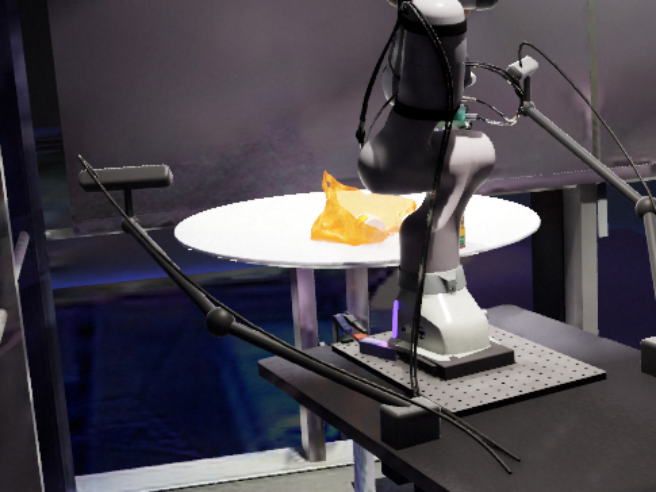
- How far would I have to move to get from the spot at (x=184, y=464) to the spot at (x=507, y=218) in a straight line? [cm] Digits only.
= 179
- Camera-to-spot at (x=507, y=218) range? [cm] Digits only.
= 283
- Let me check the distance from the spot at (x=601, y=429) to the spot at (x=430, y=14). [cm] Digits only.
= 73
